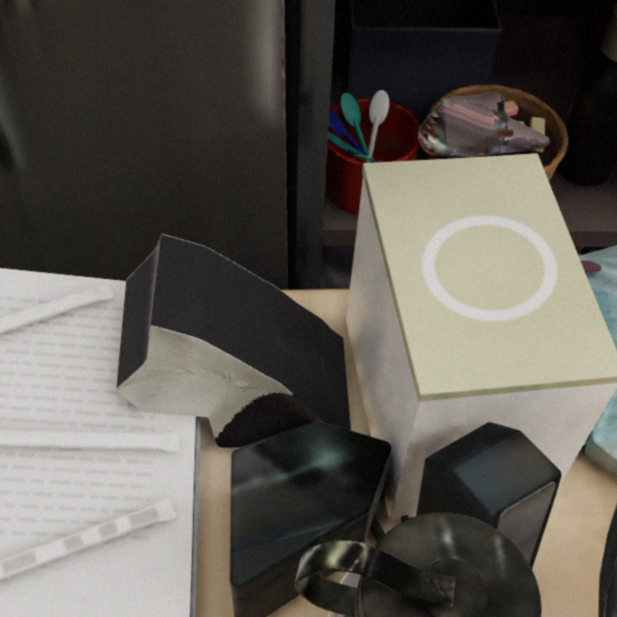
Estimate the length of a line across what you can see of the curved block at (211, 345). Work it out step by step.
Physical size ≈ 16.5 cm
Edge pixels: (124, 306), (349, 409)
Size in pixels = √((349 − 124)² + (409 − 306)²) = 247 px
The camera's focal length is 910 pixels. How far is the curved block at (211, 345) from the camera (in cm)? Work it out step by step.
Distance = focal length × physical size / size in pixels = 910 × 16.5 / 247 = 60.8 cm
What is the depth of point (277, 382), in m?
0.551
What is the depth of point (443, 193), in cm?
54.1
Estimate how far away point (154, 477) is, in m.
0.549
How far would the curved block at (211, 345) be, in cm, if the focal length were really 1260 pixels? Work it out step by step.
Distance = focal length × physical size / size in pixels = 1260 × 16.5 / 247 = 84.2 cm
